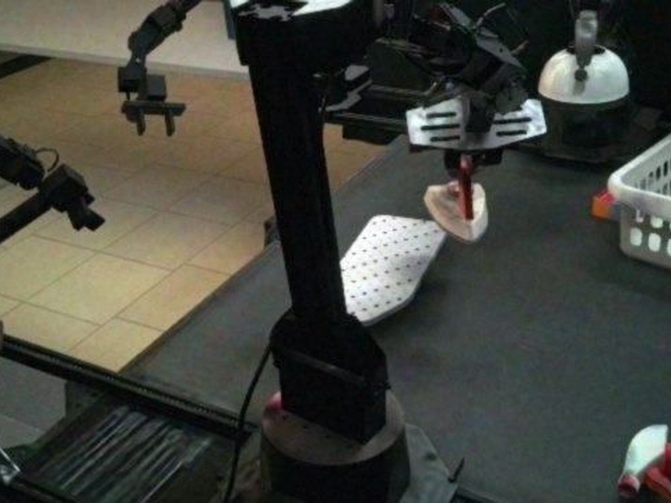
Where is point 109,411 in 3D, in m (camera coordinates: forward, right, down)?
(0.922, -0.245, 0.174)

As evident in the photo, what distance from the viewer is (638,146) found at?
143.9 cm

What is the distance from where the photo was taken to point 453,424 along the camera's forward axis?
2.909ft

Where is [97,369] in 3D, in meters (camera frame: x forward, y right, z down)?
(0.956, -0.269, 0.133)

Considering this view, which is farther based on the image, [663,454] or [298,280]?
[663,454]

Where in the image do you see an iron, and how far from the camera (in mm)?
(464, 210), 1017 mm

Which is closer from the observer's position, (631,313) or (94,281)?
(631,313)

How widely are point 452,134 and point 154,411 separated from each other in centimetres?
44.2

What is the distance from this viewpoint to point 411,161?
1495mm

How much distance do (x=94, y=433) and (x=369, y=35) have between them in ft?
1.775

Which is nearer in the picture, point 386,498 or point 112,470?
point 386,498

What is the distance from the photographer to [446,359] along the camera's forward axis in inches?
38.76

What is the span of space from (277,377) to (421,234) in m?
0.339

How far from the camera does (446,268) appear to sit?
1.165 meters

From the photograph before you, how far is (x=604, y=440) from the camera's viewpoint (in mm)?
859

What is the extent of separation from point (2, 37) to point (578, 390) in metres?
2.187

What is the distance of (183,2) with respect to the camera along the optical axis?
1.419m

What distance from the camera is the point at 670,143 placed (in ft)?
4.076
